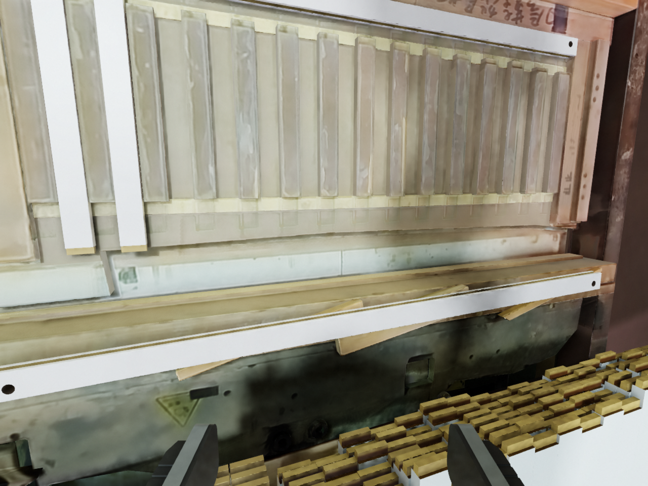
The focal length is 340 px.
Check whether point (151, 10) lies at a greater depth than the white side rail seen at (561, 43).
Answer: No.
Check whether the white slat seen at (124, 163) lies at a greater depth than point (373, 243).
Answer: No.
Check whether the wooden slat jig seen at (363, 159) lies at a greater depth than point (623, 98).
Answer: No.
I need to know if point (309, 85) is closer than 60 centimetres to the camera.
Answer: Yes.
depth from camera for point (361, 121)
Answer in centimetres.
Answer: 40
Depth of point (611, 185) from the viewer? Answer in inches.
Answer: 21
